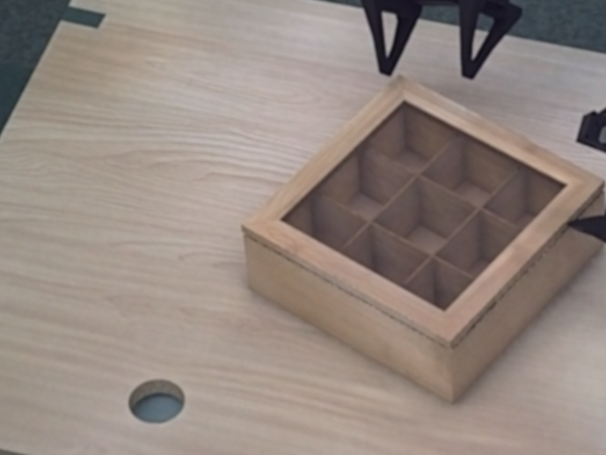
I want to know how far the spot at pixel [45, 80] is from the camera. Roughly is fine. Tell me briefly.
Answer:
Seen from the camera, the spot at pixel [45, 80] lies at a depth of 318cm.
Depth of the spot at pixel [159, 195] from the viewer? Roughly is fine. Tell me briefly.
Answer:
The spot at pixel [159, 195] sits 307cm from the camera.
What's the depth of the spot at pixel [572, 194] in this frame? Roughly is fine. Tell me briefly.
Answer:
The estimated depth of the spot at pixel [572, 194] from the camera is 292cm.
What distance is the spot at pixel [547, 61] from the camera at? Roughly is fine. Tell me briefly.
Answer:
Along the camera's viewing axis, the spot at pixel [547, 61] is 316cm out.
